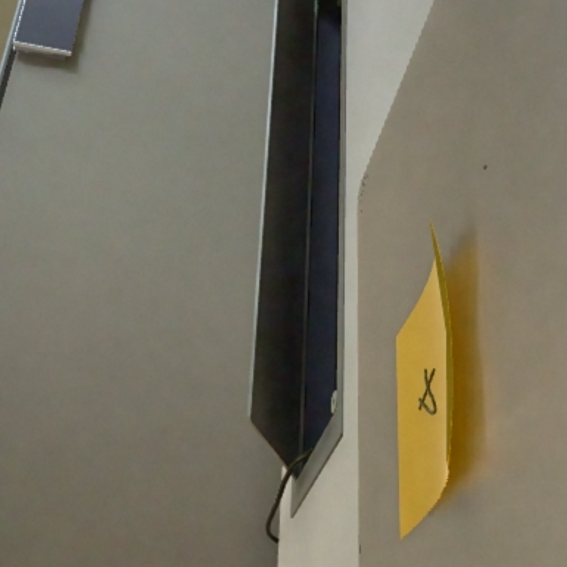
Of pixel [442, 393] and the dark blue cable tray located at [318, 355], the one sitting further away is the dark blue cable tray located at [318, 355].
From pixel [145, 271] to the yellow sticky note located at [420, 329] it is 49.0 centimeters.
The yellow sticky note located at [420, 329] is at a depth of 31.1 centimeters.
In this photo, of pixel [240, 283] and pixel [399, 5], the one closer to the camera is pixel [399, 5].
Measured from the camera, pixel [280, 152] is 66.4 centimeters away.
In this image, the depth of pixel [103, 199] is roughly 80.4 centimeters.
